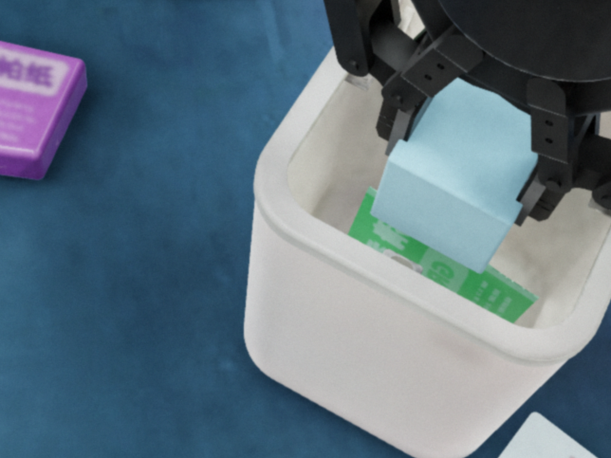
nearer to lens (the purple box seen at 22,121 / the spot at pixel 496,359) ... The spot at pixel 496,359
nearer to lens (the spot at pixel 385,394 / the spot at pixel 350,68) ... The spot at pixel 350,68
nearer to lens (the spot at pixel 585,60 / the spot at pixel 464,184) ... The spot at pixel 585,60
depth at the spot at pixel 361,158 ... 583 mm
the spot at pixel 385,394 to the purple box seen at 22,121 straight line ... 234 mm
